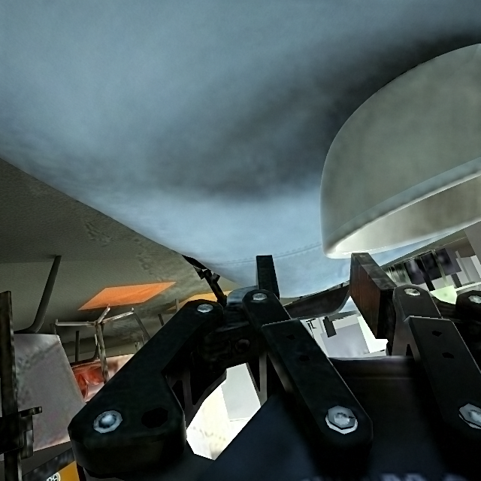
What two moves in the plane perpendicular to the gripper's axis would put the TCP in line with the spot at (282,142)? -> Left: 12 mm, up: 56 mm
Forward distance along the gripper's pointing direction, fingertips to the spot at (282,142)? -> About 35 mm
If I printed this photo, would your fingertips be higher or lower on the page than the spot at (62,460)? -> Higher
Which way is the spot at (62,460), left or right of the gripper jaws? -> Left
